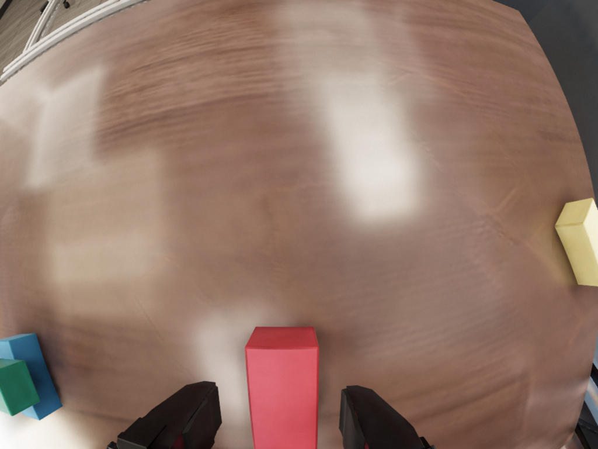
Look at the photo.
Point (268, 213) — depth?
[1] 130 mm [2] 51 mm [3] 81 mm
1
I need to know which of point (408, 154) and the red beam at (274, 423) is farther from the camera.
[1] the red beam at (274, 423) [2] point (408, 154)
2
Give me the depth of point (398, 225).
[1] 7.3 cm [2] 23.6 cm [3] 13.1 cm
3
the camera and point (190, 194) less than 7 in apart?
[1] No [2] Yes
2
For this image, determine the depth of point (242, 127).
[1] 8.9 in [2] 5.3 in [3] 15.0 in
2
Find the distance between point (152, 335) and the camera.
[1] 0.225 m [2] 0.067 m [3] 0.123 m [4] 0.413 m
3
